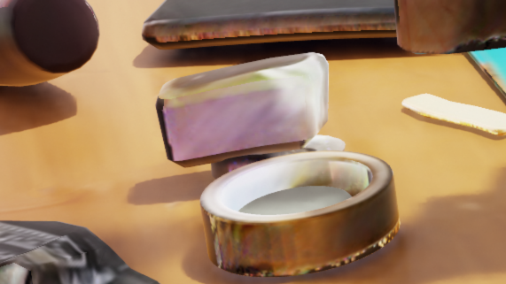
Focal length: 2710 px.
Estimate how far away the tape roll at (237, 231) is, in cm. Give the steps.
Actual size ≈ 4.6 cm
Edge pixels: (204, 229), (396, 198)
Apparent size = sqrt((396 - 204)^2 + (229 - 198)^2) = 194 px
Depth = focal length * actual size / apparent size = 2710 * 4.6 / 194 = 64.3 cm
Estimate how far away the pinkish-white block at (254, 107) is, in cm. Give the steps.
Actual size ≈ 4.3 cm
Edge pixels: (159, 123), (328, 96)
Apparent size = sqrt((328 - 159)^2 + (123 - 96)^2) = 171 px
Depth = focal length * actual size / apparent size = 2710 * 4.3 / 171 = 68.1 cm
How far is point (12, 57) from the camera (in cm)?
76.3
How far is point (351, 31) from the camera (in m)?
0.765
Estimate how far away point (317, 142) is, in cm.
70.0
